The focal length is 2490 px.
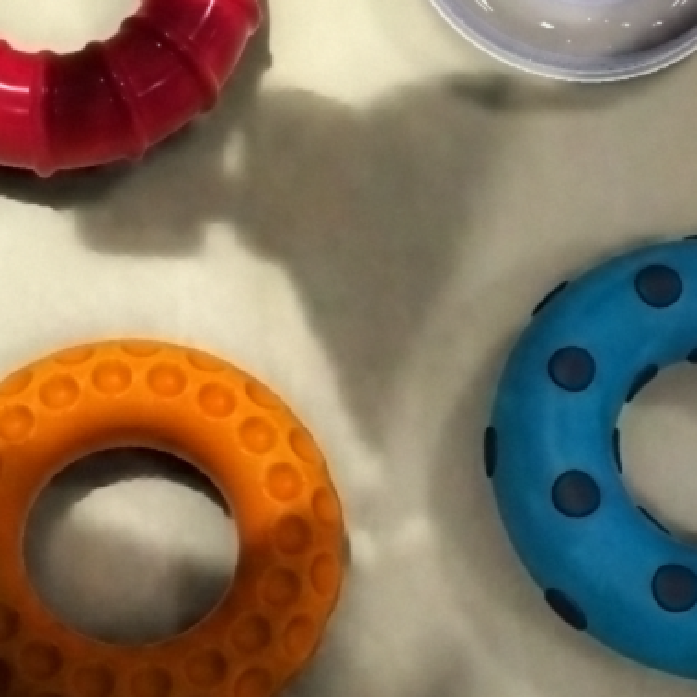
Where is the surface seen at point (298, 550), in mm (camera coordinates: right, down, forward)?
(-10, 41, 506)

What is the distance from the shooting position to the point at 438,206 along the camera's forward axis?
22.10 inches

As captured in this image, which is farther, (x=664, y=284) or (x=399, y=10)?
(x=399, y=10)

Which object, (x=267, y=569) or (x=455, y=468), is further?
(x=455, y=468)

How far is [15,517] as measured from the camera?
0.507 meters

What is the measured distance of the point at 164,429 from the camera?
1.697 feet

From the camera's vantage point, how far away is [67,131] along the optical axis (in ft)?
1.758

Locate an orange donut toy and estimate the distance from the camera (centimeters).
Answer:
(72, 674), 49.2 centimeters

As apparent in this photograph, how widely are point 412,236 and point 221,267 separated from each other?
44 mm

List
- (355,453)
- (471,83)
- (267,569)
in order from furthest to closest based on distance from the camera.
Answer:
(471,83) > (355,453) > (267,569)

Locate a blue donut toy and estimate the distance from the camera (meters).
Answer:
(650, 609), 0.505 meters

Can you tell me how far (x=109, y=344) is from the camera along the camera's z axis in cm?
52.2

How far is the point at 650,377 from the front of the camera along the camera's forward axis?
534 millimetres

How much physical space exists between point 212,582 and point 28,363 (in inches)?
2.48

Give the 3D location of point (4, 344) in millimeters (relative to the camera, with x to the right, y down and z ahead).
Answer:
(-75, -1, 540)

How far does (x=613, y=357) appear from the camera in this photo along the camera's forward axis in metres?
0.524

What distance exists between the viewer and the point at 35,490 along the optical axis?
0.515 m

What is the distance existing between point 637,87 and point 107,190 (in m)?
0.125

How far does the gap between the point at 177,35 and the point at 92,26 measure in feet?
0.123
